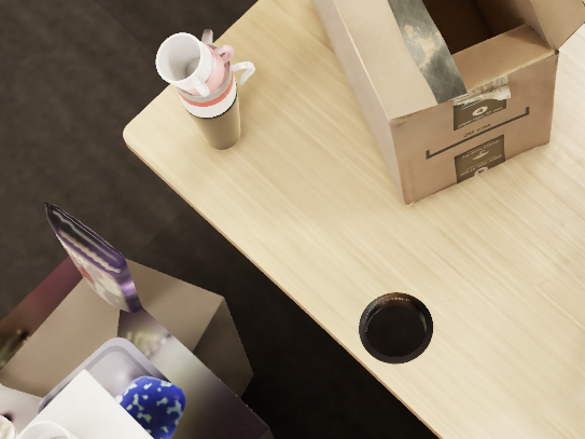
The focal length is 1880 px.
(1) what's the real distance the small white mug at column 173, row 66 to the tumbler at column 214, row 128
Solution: about 0.13 m
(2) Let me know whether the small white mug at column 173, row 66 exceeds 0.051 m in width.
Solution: yes
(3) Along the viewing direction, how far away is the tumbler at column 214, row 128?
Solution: about 2.40 m
